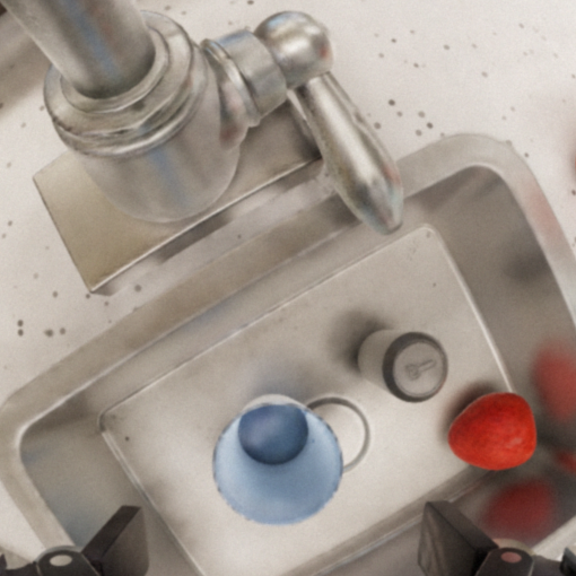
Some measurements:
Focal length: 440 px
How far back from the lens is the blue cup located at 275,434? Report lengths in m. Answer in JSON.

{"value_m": 0.213}

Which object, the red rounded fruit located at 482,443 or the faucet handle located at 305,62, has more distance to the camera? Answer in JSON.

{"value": "red rounded fruit"}

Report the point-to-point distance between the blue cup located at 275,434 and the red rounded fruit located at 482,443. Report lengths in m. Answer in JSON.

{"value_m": 0.103}

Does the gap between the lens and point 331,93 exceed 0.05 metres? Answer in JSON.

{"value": true}

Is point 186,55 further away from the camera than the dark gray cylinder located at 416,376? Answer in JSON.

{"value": false}

